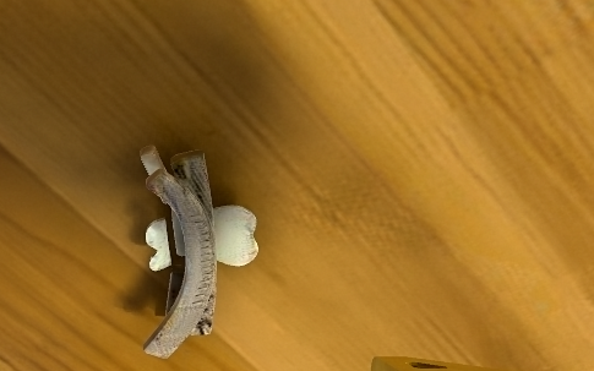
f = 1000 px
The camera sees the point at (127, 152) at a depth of 20.6 cm.
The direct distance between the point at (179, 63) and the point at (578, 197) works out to 9.4 cm.
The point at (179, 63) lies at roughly 19.2 cm from the camera.
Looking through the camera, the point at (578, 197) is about 22.6 cm away.
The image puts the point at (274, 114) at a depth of 20.3 cm.
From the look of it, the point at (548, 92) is 20.6 cm from the camera.
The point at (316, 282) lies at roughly 23.6 cm from the camera.
